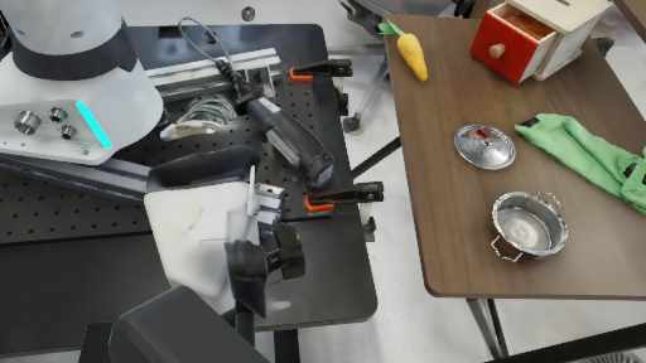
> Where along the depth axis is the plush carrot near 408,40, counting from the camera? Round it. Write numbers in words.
eighty-one centimetres
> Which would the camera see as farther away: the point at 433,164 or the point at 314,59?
the point at 314,59
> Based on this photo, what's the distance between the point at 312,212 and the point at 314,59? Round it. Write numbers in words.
thirty-four centimetres
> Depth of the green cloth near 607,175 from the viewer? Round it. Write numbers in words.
sixty-eight centimetres
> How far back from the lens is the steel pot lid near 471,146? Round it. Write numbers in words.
seventy centimetres
